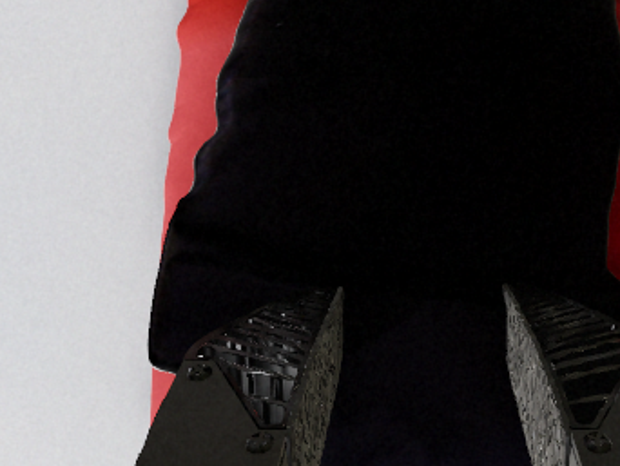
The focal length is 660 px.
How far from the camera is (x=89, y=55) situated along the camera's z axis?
0.825 ft

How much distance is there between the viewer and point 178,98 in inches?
9.00

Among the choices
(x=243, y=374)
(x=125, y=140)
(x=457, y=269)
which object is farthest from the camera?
(x=125, y=140)

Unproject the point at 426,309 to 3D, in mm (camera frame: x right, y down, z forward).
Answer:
(30, 19, 167)

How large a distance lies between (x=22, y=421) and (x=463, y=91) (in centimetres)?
21.3

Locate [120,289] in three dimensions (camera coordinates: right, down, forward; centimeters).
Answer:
(-6.9, 2.0, 26.4)

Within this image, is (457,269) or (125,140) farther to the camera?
(125,140)

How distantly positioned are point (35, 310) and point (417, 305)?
0.543ft

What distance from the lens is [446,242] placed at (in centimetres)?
16.9

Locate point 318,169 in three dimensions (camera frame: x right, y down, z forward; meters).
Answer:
(0.003, -0.018, 0.180)

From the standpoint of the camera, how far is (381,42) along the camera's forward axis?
175 mm

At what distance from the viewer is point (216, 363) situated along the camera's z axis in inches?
5.53

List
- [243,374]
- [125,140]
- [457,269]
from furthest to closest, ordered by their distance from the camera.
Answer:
[125,140], [457,269], [243,374]

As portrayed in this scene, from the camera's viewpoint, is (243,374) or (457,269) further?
(457,269)

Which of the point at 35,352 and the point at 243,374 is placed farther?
the point at 35,352

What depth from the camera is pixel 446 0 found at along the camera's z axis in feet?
0.584

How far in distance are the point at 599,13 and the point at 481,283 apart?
9.0 cm

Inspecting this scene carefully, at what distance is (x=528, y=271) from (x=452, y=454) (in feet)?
0.167

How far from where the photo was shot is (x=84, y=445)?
27.7 centimetres

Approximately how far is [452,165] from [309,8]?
6.5 cm

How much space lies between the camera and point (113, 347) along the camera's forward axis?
26.9cm

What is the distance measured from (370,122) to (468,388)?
0.074 meters

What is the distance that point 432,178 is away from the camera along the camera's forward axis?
0.556 ft
